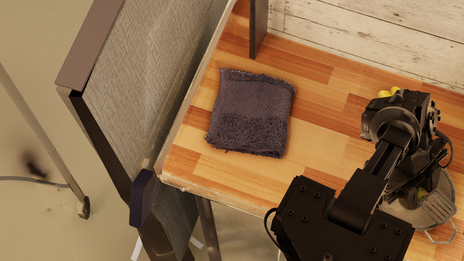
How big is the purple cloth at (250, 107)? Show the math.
Actual size ≈ 11.2 cm
Endpoints: (242, 153), (256, 73)
Size in the image = sqrt((256 - 242)^2 + (153 - 73)^2) = 81 px
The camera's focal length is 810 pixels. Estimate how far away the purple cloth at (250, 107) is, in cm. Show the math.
Distance from the camera = focal length * actual size / size in the image = 810 * 11.2 / 81 = 112.0 cm
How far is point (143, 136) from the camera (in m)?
1.035
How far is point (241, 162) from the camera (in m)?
1.042
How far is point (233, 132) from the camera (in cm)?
105.0
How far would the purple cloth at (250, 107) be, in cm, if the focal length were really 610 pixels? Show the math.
Distance from the camera = focal length * actual size / size in the image = 610 * 11.2 / 81 = 84.3 cm
